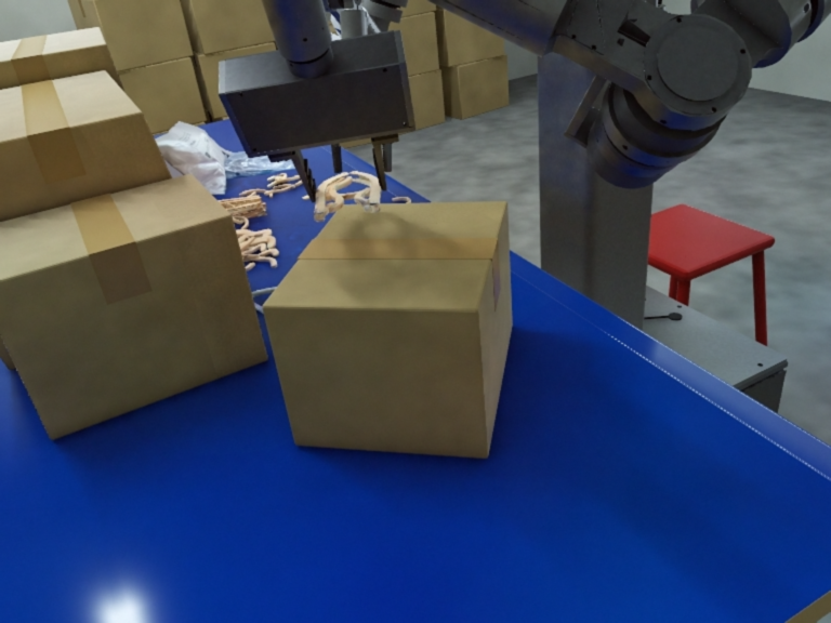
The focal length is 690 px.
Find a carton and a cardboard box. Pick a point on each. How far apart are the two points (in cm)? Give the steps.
Carton: pixel (160, 295), depth: about 77.5 cm
Cardboard box: pixel (86, 127), depth: about 84.8 cm
Gap in the image plane: about 24.0 cm
Depth gap = 84.8 - 77.5 = 7.3 cm
Straight-line distance = sqrt(gap in the image plane^2 + depth gap^2) = sqrt(24.0^2 + 7.3^2) = 25.1 cm
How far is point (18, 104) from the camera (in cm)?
100.5
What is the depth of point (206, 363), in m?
0.836
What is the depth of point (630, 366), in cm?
78.8
